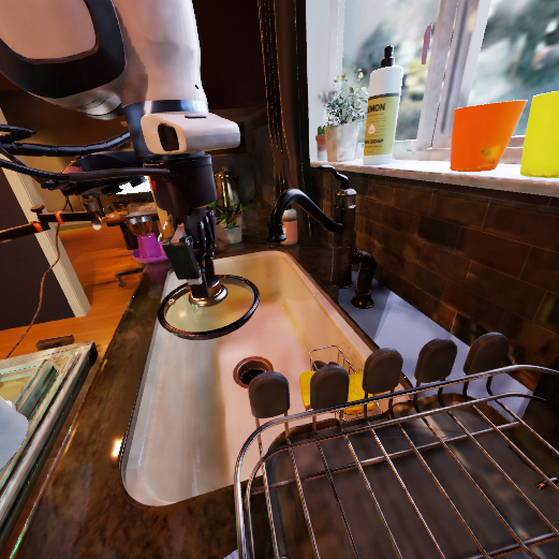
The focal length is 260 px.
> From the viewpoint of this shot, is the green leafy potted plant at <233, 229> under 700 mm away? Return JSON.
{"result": false}
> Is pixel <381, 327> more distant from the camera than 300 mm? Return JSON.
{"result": true}
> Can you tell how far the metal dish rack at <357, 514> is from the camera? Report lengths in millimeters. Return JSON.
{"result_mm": 257}
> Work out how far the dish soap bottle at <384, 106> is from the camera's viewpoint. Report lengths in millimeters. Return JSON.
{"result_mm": 525}
